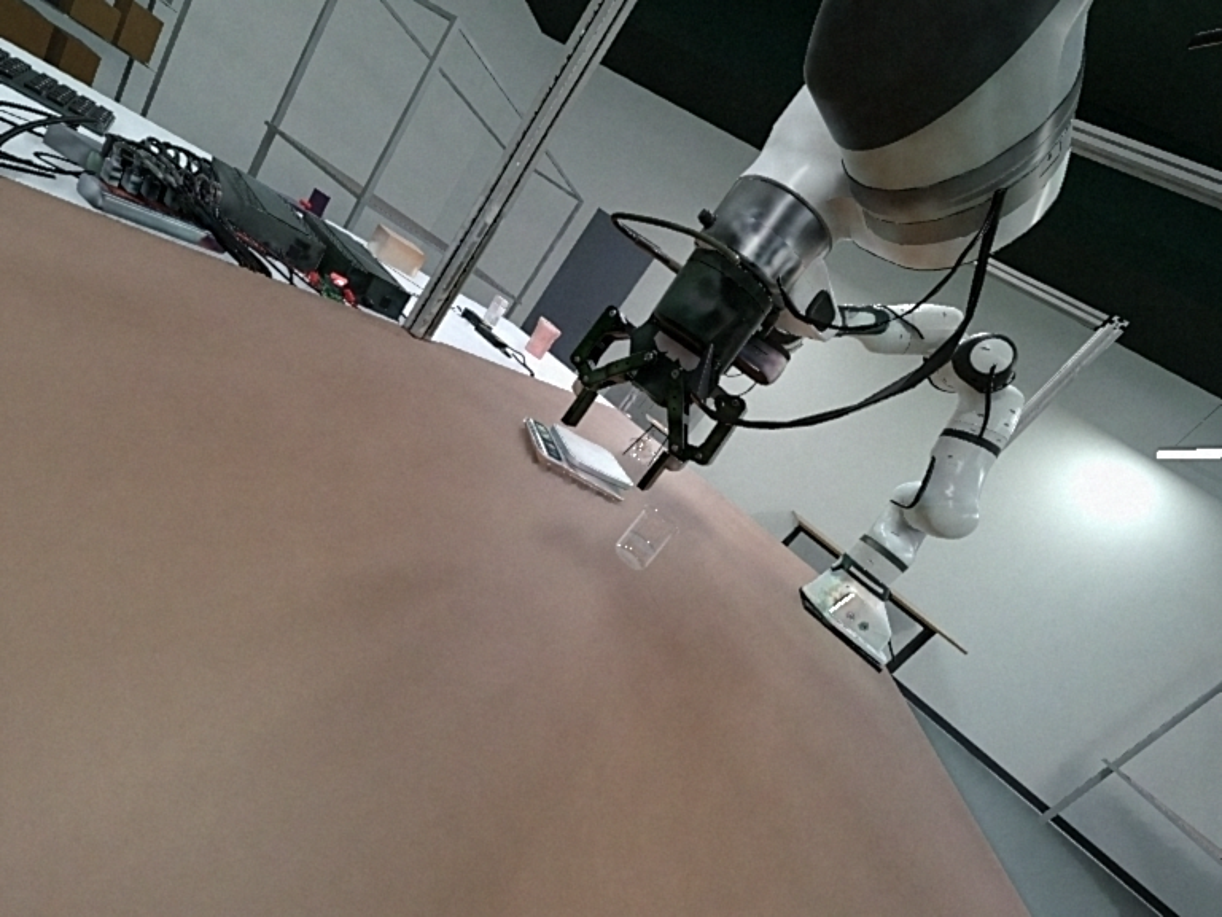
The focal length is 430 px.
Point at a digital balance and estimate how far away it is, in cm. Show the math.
Location: (551, 443)
Opposite edges: (528, 433), (633, 485)
Apparent span = √((633 - 528)² + (485 - 433)²) = 117 px
Actual span ≈ 20.2 cm
Distance = focal length · actual span / apparent span = 430 · 20.2 / 117 = 74.2 cm
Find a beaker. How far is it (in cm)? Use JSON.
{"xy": [653, 538], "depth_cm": 54.2}
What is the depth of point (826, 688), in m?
0.649
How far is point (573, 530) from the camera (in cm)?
54.1
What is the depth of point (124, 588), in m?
0.189
